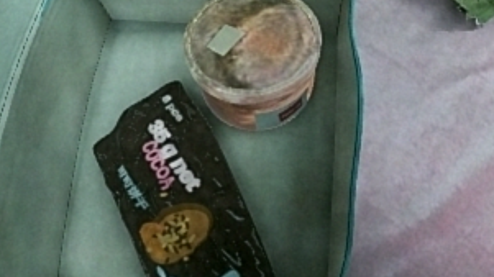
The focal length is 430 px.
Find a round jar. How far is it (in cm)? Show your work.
Pixel: (265, 113)
Edge pixels: (212, 110), (308, 98)
Size in pixels = sqrt((308 - 212)^2 + (110 - 98)^2) = 97 px
True size: about 6.7 cm
Distance from the camera = focal length * true size / size in pixels = 430 * 6.7 / 97 = 29.7 cm
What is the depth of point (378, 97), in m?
0.32
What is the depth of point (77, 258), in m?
0.28
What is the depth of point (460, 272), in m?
0.28
